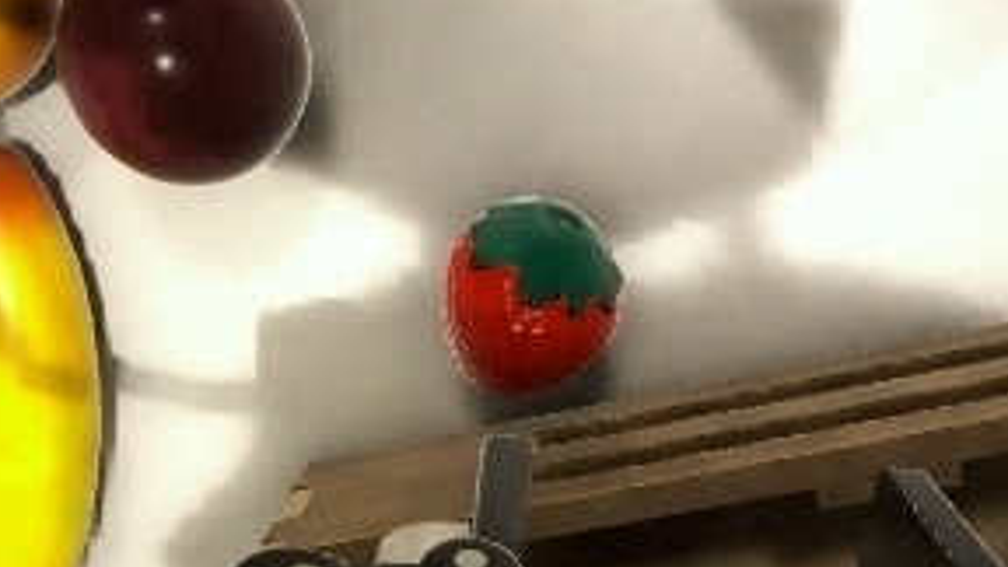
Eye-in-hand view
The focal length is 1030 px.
Quick check: width of the small red strawberry toy at (509, 327)?
roughly 4.0 centimeters

Which one's further back, the dark red plum toy at (176, 99) or the yellow banana toy at (40, 533)?
the yellow banana toy

